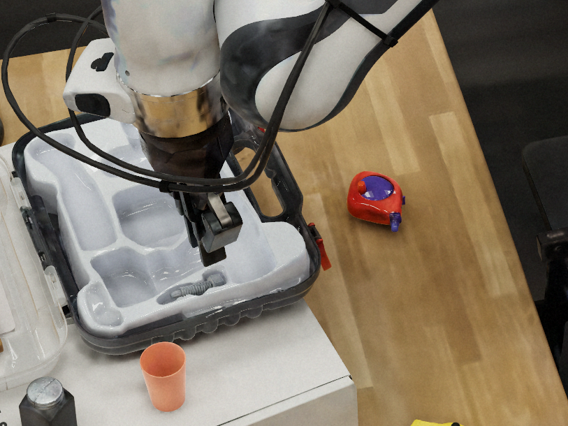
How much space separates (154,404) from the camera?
75.73 inches

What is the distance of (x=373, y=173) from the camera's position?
2231 millimetres

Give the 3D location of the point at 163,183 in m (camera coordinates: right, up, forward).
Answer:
(-0.095, 0.023, 1.729)

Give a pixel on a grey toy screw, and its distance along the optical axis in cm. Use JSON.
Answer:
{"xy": [182, 292], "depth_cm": 194.0}

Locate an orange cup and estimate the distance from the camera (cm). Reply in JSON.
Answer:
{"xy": [162, 361], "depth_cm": 192.5}

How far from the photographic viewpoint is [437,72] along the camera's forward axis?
2368mm

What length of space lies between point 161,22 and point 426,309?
598 millimetres

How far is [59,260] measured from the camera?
2.013m

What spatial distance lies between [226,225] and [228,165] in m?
0.285

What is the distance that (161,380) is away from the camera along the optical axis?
1.886 m

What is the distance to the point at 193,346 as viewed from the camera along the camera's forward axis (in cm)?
197.7

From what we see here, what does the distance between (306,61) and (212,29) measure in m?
0.122

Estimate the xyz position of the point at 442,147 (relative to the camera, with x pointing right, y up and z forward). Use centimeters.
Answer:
(16.4, 6.8, 229.0)

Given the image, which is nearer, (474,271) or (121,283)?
(121,283)

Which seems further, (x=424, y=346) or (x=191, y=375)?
(x=424, y=346)

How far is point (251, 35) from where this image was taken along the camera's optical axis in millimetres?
1587

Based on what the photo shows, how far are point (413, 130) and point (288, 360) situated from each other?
43.3 centimetres

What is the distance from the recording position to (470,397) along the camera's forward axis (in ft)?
6.766

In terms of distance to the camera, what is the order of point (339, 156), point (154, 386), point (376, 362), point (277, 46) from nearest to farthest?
point (277, 46), point (154, 386), point (376, 362), point (339, 156)
